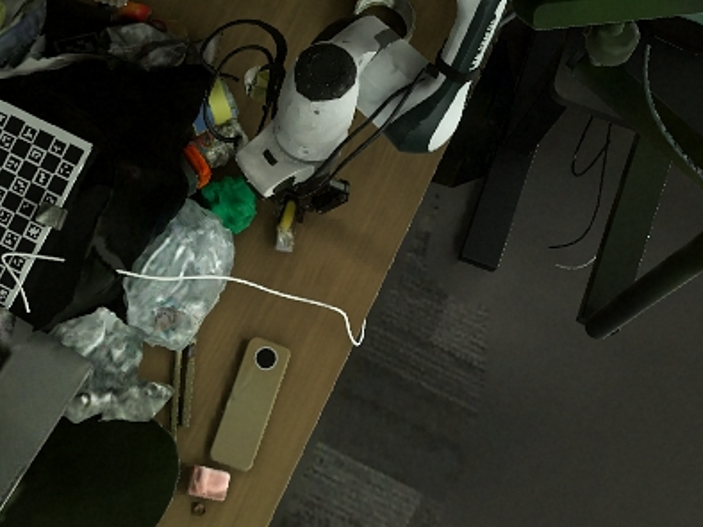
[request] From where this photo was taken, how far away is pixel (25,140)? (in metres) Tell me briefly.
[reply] Close to 1.75 m.
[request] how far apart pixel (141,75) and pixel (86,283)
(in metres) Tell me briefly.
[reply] Just about 0.30 m.
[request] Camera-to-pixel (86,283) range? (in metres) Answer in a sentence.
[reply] Its depth is about 1.72 m.
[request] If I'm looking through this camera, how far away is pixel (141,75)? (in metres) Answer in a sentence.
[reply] I'd say 1.85 m.
